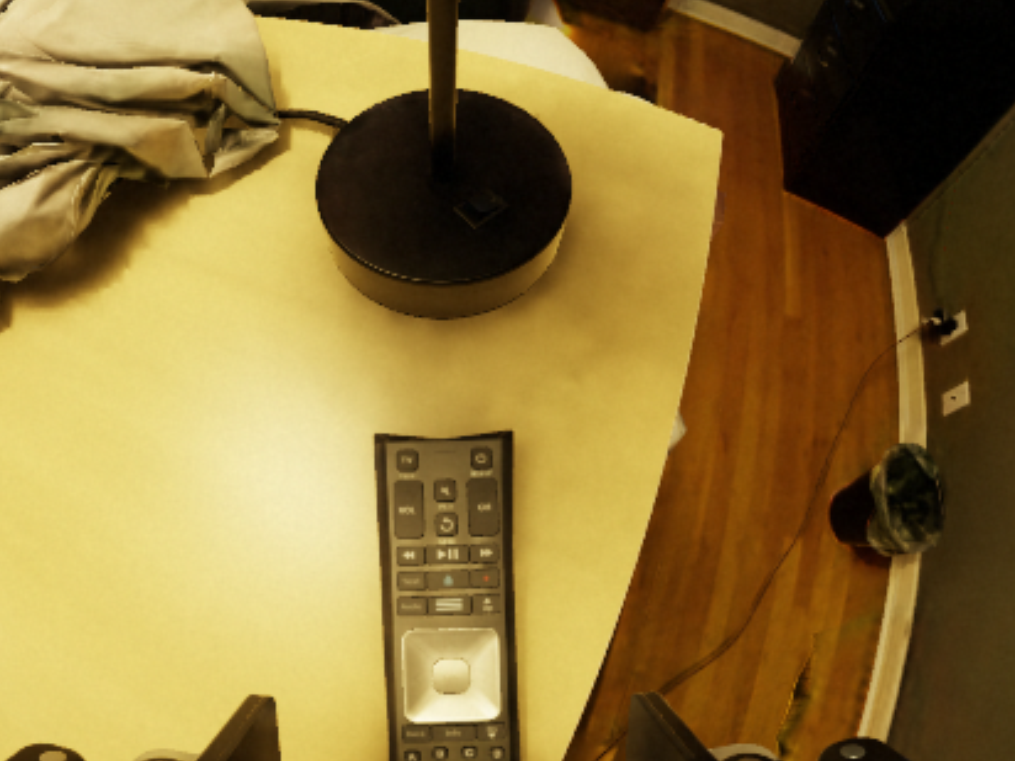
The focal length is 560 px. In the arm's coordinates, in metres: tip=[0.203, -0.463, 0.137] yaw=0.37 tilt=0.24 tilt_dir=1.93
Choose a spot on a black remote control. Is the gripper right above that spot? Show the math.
Black remote control: pixel (422, 614)
Spot straight below the gripper: (450, 682)
Offset right in the picture: about -0.010 m
Offset up in the picture: about 0.025 m
Picture right, in the arm's axes = (cos(yaw), sin(yaw)) = (cos(0.37), sin(0.37)) = (0.932, 0.362)
Picture up, in the arm's axes = (-sin(yaw), cos(yaw)) = (-0.362, 0.932)
Move = offset right * picture right + offset up * picture up = -0.010 * (0.932, 0.362) + 0.025 * (-0.362, 0.932) = (-0.018, 0.020) m
New position = tip + move = (0.203, -0.463) + (-0.018, 0.020) = (0.185, -0.443) m
Length of the move = sqrt((-0.018)^2 + 0.020^2) = 0.027 m
Lined up (within 0.02 m)? 0.027 >= 0.02, so no
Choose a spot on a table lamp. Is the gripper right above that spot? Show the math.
Table lamp: pixel (498, 203)
Spot straight below the gripper: (450, 682)
Offset right in the picture: about 0.022 m
Offset up in the picture: about 0.190 m
Picture right, in the arm's axes = (cos(yaw), sin(yaw)) = (cos(0.37), sin(0.37)) = (0.932, 0.362)
Picture up, in the arm's axes = (-sin(yaw), cos(yaw)) = (-0.362, 0.932)
Move = offset right * picture right + offset up * picture up = 0.022 * (0.932, 0.362) + 0.190 * (-0.362, 0.932) = (-0.048, 0.185) m
New position = tip + move = (0.203, -0.463) + (-0.048, 0.185) = (0.155, -0.278) m
Length of the move = sqrt((-0.048)^2 + 0.185^2) = 0.191 m
Lined up (within 0.02 m)? 0.191 >= 0.02, so no
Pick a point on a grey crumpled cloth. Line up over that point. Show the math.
Grey crumpled cloth: pixel (43, 82)
Spot straight below the gripper: (450, 682)
Offset right in the picture: about -0.192 m
Offset up in the picture: about 0.235 m
Picture right, in the arm's axes = (cos(yaw), sin(yaw)) = (cos(0.37), sin(0.37)) = (0.932, 0.362)
Picture up, in the arm's axes = (-sin(yaw), cos(yaw)) = (-0.362, 0.932)
Move = offset right * picture right + offset up * picture up = -0.192 * (0.932, 0.362) + 0.235 * (-0.362, 0.932) = (-0.264, 0.150) m
New position = tip + move = (0.203, -0.463) + (-0.264, 0.150) = (-0.061, -0.313) m
Length of the move = sqrt((-0.264)^2 + 0.150^2) = 0.304 m
Lined up before the move (within 0.02 m)? 0.304 >= 0.02, so no
